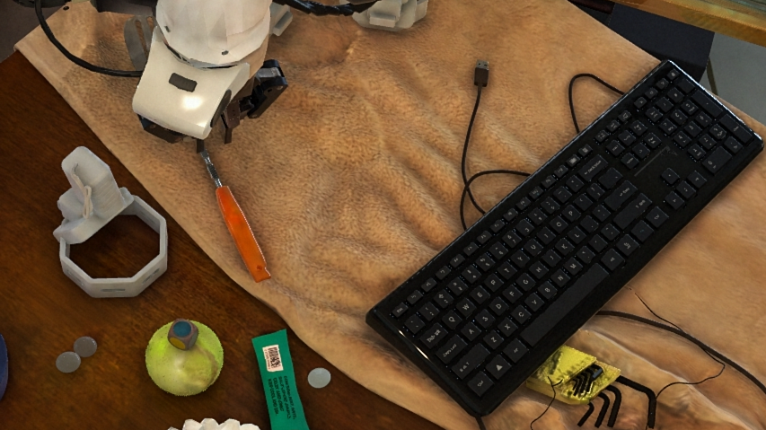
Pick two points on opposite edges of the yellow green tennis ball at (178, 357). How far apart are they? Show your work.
Actual size ≈ 6.5 cm
Endpoints: (144, 357), (223, 357)
Apparent size = 223 - 144 = 79 px
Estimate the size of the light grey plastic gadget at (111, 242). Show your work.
Actual size ≈ 10.9 cm
Endpoints: (61, 196), (152, 281)
Apparent size = √((152 - 61)² + (281 - 196)²) = 125 px
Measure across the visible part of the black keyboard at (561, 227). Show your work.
Actual size ≈ 13.9 cm
Endpoints: (519, 184), (620, 289)
Apparent size = √((620 - 519)² + (289 - 184)²) = 146 px
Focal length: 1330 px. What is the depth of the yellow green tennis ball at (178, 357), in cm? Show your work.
Distance = focal length · actual size / apparent size = 1330 · 6.5 / 79 = 109.4 cm
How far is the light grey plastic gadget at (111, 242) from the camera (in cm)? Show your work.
Distance = focal length · actual size / apparent size = 1330 · 10.9 / 125 = 116.0 cm
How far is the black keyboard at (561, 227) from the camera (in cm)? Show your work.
Distance = focal length · actual size / apparent size = 1330 · 13.9 / 146 = 126.6 cm
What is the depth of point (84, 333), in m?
1.165
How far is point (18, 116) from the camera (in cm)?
127.2
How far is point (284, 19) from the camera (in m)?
1.329
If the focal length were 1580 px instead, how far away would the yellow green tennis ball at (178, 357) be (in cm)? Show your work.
Distance = focal length · actual size / apparent size = 1580 · 6.5 / 79 = 130.0 cm
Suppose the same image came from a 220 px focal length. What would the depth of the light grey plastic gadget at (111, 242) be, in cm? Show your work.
Distance = focal length · actual size / apparent size = 220 · 10.9 / 125 = 19.2 cm
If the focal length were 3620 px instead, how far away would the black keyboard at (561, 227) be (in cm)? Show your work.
Distance = focal length · actual size / apparent size = 3620 · 13.9 / 146 = 344.6 cm
